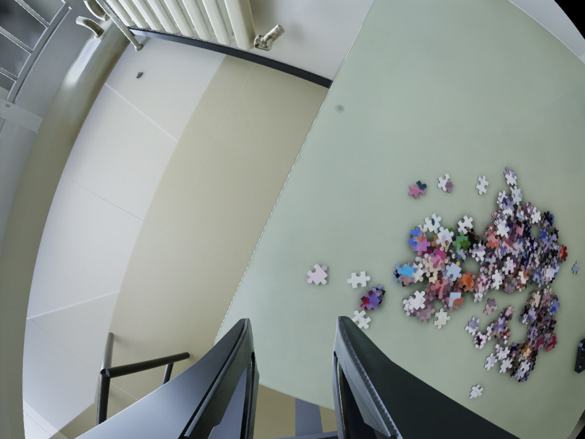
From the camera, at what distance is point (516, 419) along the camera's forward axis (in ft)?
1.061

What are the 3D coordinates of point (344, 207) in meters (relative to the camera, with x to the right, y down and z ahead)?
(0.062, -0.015, 0.345)

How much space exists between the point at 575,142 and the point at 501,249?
298mm

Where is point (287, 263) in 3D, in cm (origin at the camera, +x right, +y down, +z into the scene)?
(-0.6, 5.2, 34.3)

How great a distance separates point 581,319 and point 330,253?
0.514 m

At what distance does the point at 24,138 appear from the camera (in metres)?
0.913

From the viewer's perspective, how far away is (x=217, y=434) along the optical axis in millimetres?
70

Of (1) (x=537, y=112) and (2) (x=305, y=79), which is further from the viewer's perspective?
(2) (x=305, y=79)

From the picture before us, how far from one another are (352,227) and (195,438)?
0.317 metres

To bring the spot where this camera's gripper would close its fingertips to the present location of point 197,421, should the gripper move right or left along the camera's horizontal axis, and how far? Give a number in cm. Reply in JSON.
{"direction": "left", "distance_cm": 1.7}

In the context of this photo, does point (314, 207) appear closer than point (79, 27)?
Yes

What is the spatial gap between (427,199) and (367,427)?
325 mm

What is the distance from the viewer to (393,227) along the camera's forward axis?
0.344 metres

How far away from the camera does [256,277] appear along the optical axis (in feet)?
1.122

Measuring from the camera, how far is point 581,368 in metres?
0.313

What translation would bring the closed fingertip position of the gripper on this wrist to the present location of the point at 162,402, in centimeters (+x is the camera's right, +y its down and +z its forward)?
(-2.5, -0.4, -5.2)

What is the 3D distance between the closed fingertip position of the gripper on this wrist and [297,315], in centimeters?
25.4

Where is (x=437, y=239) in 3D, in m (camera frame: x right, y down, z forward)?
(0.180, 0.025, 0.332)

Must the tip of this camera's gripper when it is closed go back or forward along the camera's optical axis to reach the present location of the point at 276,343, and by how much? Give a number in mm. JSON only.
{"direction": "forward", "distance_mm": 240}

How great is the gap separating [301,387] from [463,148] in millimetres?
384

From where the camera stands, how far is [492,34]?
1.177ft

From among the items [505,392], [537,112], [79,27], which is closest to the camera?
[505,392]

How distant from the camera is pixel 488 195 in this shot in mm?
344

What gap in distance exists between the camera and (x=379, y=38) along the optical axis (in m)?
0.358

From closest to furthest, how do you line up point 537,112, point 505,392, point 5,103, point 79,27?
point 505,392 → point 537,112 → point 5,103 → point 79,27

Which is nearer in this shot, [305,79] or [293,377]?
[293,377]

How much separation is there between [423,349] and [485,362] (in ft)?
0.390
